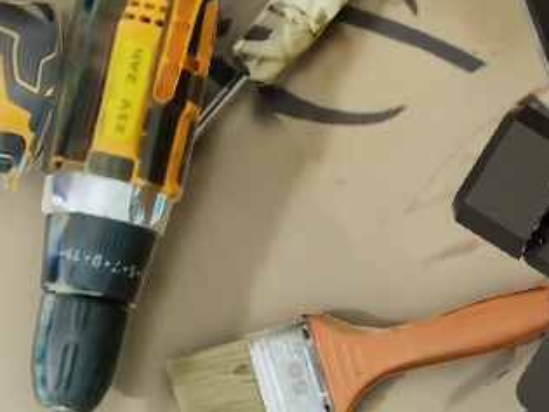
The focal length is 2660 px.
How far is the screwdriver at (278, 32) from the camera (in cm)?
133.0
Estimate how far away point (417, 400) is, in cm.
131.6
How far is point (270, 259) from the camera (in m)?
1.32
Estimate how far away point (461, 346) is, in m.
1.31
